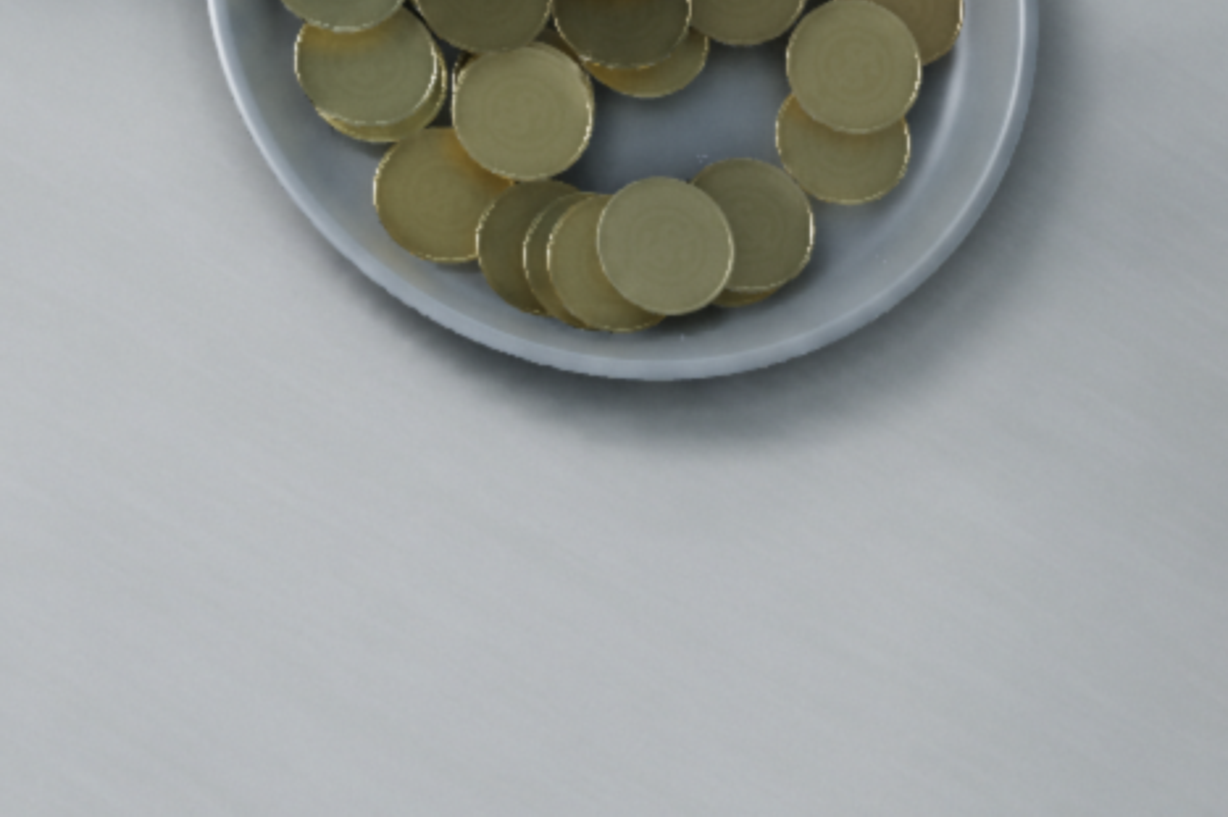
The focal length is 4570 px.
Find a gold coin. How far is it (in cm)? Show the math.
Pixel: (674, 235)
Edge pixels: (665, 176), (665, 315)
Span in pixels = 315 - 176 = 139 px
Real span ≈ 3.4 cm
Depth = focal length · real span / span in pixels = 4570 · 3.4 / 139 = 111.8 cm
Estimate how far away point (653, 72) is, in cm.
108.9
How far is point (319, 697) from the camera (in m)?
1.016
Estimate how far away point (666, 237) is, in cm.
107.0
